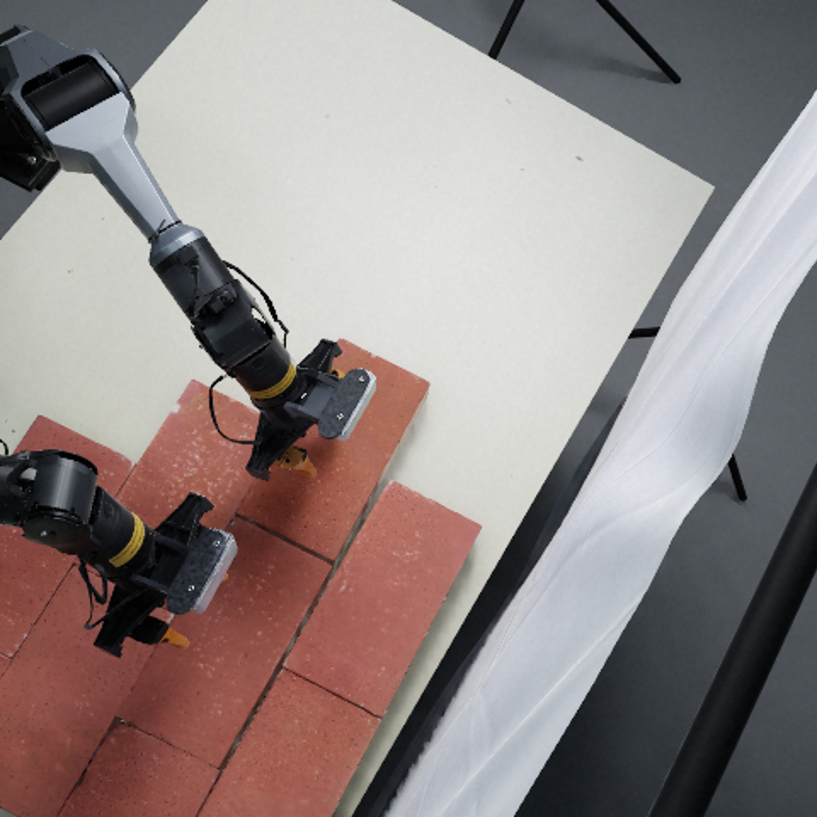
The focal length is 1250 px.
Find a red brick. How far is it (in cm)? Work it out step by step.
Pixel: (278, 759)
Edge pixels: (240, 741), (342, 795)
Span in pixels = √((342 − 240)² + (795 − 741)²) = 115 px
Actual span ≈ 11.8 cm
Distance from the camera = focal length × actual span ÷ span in pixels = 1250 × 11.8 ÷ 115 = 128.3 cm
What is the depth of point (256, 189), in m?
1.550
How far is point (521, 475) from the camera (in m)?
1.485
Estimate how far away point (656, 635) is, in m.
2.223
